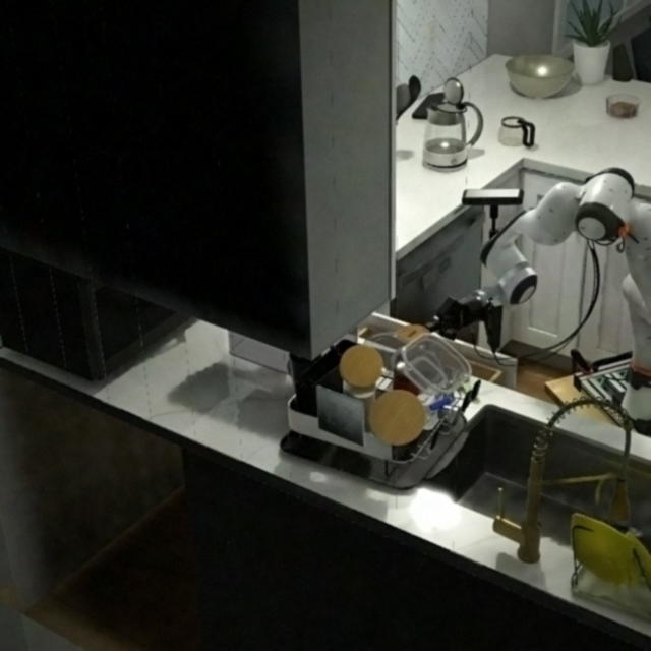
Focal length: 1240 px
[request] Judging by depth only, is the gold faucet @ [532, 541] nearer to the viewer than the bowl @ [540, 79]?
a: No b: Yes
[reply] b
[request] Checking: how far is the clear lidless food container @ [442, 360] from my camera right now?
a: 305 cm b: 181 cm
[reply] a
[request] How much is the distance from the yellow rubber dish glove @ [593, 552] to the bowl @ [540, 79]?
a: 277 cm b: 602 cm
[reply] a
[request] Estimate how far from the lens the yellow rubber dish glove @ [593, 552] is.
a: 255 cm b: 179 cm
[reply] a
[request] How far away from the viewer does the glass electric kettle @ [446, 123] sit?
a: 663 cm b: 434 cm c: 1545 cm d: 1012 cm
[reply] b
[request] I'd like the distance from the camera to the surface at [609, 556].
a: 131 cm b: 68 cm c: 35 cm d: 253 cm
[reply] d
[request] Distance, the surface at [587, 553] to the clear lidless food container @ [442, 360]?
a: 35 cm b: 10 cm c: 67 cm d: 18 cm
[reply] c
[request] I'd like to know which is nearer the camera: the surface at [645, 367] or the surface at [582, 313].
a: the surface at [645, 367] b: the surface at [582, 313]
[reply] a
